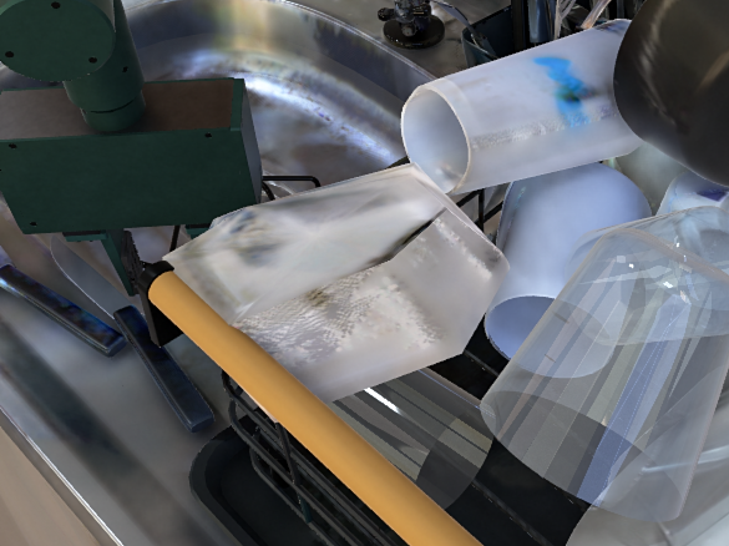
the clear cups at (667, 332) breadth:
0.084m.
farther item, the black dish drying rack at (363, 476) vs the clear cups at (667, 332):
The clear cups.
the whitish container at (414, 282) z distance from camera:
0.463m.
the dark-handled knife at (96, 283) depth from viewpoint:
0.682m.
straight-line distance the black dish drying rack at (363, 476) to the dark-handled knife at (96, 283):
0.360m.
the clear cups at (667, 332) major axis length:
0.137m.
